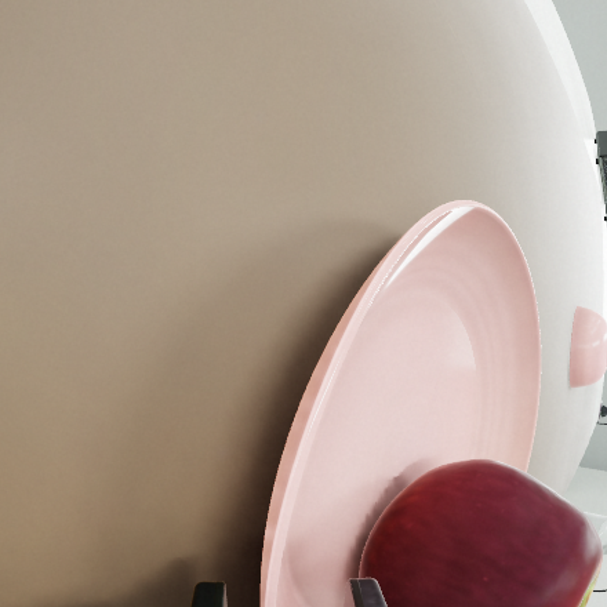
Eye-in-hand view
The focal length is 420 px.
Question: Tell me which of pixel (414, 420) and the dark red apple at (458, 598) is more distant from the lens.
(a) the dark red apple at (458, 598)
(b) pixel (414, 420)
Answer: b

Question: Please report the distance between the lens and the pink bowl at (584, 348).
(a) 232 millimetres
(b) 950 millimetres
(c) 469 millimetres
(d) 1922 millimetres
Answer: c

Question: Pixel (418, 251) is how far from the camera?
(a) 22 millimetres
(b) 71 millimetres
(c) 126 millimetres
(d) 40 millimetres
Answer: c

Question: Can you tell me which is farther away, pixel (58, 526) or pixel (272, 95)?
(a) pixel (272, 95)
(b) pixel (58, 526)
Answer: a

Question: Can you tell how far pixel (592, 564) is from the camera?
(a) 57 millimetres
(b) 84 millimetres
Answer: b

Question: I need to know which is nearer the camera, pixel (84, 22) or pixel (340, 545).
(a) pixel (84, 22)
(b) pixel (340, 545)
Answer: a

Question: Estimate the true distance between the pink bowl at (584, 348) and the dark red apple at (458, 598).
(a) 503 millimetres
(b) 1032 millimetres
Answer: a

